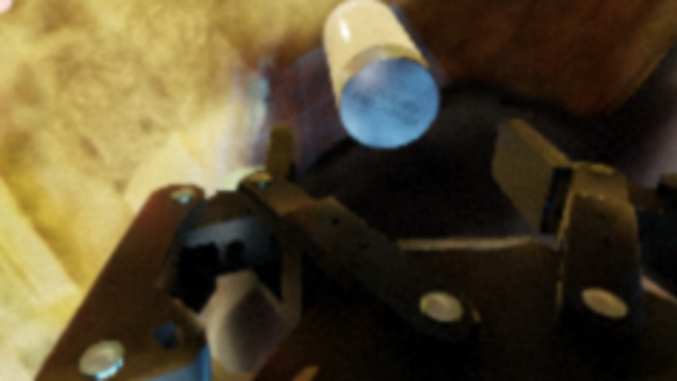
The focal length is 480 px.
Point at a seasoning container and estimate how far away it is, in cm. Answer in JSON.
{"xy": [359, 24], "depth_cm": 23.2}
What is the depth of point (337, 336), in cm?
7.9
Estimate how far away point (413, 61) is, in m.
0.194
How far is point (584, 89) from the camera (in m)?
0.309
